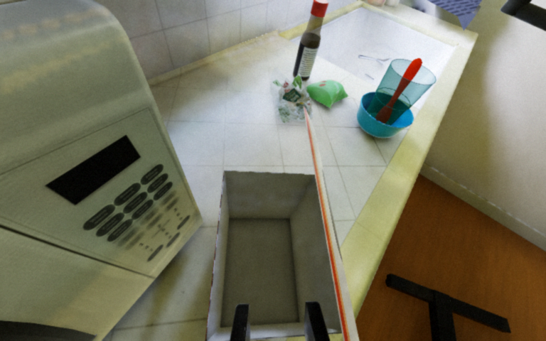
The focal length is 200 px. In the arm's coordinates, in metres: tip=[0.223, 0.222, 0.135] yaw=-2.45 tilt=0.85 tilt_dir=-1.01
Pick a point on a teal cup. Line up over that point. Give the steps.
Teal cup: pixel (397, 99)
Spot straight below the gripper: (255, 312)
Gap right in the picture ≈ 0.252 m
Gap up in the picture ≈ 0.337 m
Picture right, in the arm's axes = (cos(yaw), sin(yaw)) = (cos(-2.45), sin(-2.45)) = (-0.770, -0.638)
Picture up, in the arm's axes = (-sin(yaw), cos(yaw)) = (0.638, -0.770)
Move = gap right × picture right + gap up × picture up = 0.252 × (-0.770, -0.638) + 0.337 × (0.638, -0.770) = (0.021, -0.420) m
Target = tip + move = (0.223, 0.222) + (0.021, -0.420) = (0.244, -0.198) m
Distance to move = √(0.021² + (-0.420)²) = 0.421 m
Lined up to begin with (within 0.02 m)? 0.421 ≥ 0.02, so no
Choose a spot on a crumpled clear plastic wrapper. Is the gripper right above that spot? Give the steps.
Crumpled clear plastic wrapper: pixel (291, 101)
Spot straight below the gripper: (255, 312)
Gap right in the picture ≈ 0.059 m
Gap up in the picture ≈ 0.383 m
Picture right, in the arm's axes = (cos(yaw), sin(yaw)) = (cos(-2.45), sin(-2.45)) = (-0.770, -0.638)
Picture up, in the arm's axes = (-sin(yaw), cos(yaw)) = (0.638, -0.770)
Move = gap right × picture right + gap up × picture up = 0.059 × (-0.770, -0.638) + 0.383 × (0.638, -0.770) = (0.199, -0.333) m
Target = tip + move = (0.223, 0.222) + (0.199, -0.333) = (0.422, -0.111) m
Distance to move = √(0.199² + (-0.333)²) = 0.388 m
Lined up (within 0.02 m)? 0.388 ≥ 0.02, so no
